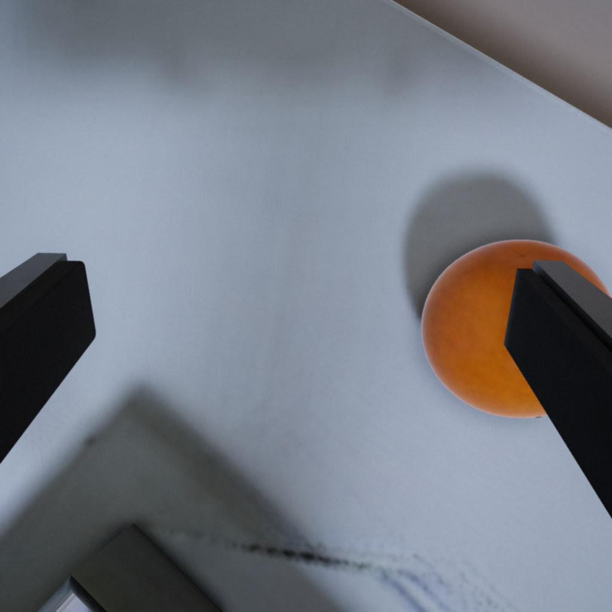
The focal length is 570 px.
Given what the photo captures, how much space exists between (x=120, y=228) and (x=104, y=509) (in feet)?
0.27

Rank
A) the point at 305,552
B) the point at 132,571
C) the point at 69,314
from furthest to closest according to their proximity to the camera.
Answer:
the point at 305,552 > the point at 132,571 > the point at 69,314

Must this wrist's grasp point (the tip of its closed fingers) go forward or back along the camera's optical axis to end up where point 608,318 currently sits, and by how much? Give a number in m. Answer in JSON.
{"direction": "back", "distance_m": 0.020}

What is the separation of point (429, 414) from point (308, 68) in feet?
0.37

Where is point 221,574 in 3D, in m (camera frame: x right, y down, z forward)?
(-0.024, 0.075, 0.159)

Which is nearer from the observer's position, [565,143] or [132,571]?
[132,571]

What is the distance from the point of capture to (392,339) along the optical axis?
16.7 cm

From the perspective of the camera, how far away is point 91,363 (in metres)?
0.17

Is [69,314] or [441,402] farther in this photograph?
[441,402]

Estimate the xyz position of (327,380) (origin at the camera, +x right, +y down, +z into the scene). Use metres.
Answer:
(0.006, 0.022, 0.166)

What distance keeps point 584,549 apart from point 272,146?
148 millimetres

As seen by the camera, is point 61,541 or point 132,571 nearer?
point 132,571

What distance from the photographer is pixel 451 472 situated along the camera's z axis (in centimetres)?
16.2

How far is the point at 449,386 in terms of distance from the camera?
14.0cm

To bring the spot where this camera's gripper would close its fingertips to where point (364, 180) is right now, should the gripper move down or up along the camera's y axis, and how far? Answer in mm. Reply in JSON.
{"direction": "up", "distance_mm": 38}

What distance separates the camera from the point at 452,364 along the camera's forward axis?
0.437 feet

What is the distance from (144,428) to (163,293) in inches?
1.56

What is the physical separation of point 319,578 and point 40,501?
0.269 ft

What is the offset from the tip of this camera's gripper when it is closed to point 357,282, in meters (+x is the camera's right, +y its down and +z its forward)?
(0.016, -0.006, 0.087)

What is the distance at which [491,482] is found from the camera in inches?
6.38

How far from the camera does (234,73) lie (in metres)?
0.18

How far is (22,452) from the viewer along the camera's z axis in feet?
0.54

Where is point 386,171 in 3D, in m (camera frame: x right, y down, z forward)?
(0.025, -0.041, 0.174)

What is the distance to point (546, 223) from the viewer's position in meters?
0.17

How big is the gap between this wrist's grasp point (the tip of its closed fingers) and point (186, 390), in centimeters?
9.3

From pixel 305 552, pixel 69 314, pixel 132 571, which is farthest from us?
pixel 305 552

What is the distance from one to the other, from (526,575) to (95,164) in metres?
0.17
